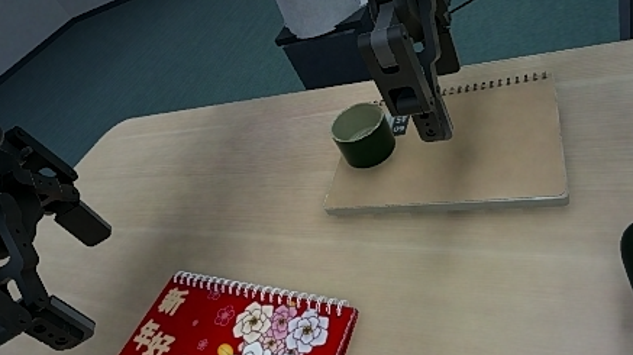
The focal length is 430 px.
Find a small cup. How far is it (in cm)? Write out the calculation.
Position in the image: (367, 131)
Edges: (339, 148), (388, 123)
Size in pixels = sqrt((388 - 339)^2 + (148 - 123)^2) = 55 px
Actual size ≈ 5.3 cm
Depth = focal length * actual size / size in pixels = 430 * 5.3 / 55 = 41.4 cm
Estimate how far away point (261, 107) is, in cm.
63.7
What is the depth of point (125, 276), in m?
0.492
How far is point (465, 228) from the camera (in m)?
0.347
